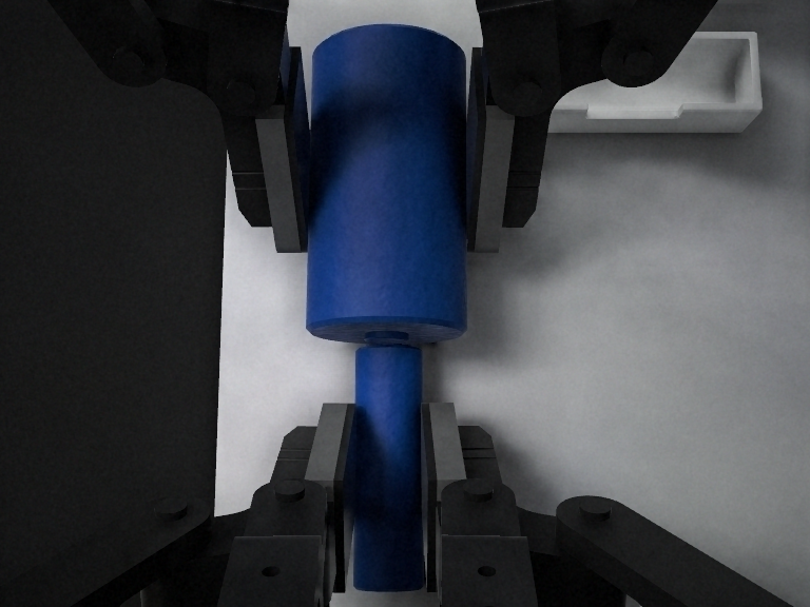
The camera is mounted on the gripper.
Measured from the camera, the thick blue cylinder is nineteen centimetres away.
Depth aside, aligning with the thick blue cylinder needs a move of zero centimetres left and six centimetres up.
